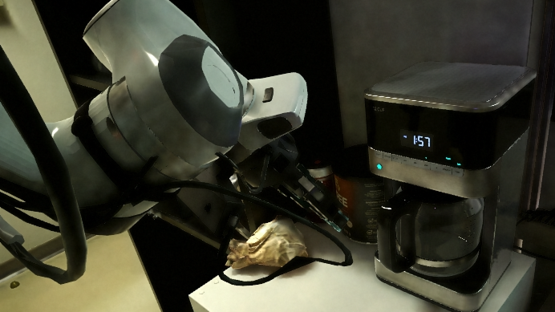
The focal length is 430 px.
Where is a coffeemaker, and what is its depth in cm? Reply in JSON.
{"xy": [451, 151], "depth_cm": 58.7}
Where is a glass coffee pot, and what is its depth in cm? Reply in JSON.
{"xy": [430, 217], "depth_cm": 67.7}
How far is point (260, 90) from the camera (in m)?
0.440
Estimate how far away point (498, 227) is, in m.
0.681
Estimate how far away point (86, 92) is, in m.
1.470
